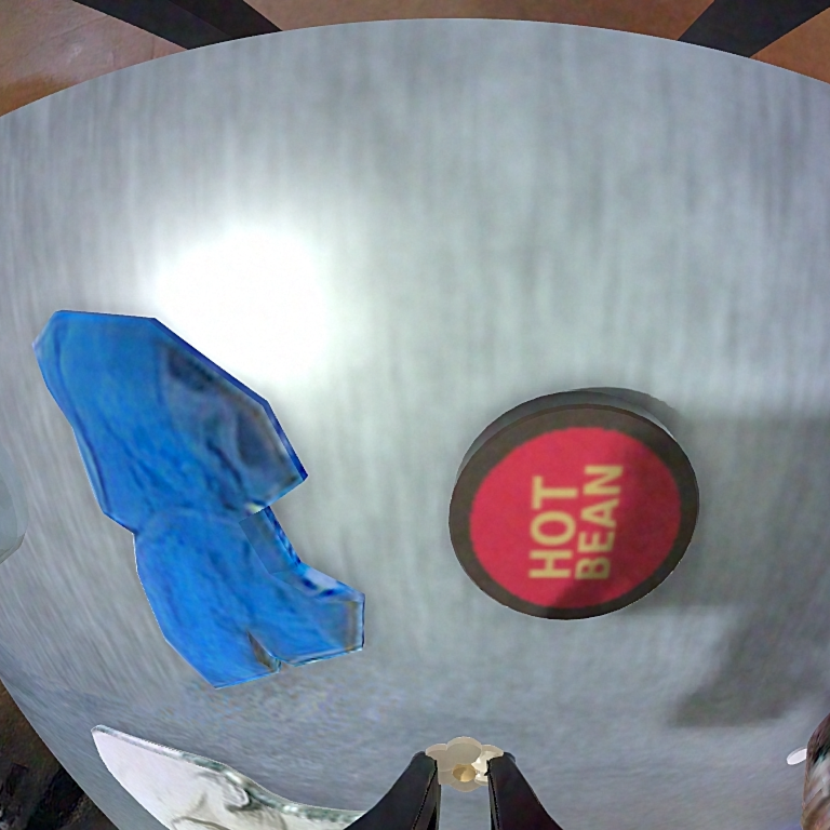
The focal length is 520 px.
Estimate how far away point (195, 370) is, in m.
0.134
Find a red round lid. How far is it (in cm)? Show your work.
Position in the image: (617, 516)
Endpoints: (449, 505), (698, 505)
Apparent size = 698 - 449 = 249 px
Physical size ≈ 7.0 cm
Distance from the camera = focal length * physical size / apparent size = 520 * 7.0 / 249 = 14.6 cm
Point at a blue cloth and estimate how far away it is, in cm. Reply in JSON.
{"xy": [191, 476], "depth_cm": 14.1}
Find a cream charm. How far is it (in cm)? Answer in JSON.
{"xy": [460, 768], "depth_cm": 10.0}
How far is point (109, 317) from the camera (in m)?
0.131
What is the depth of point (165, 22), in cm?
25.1
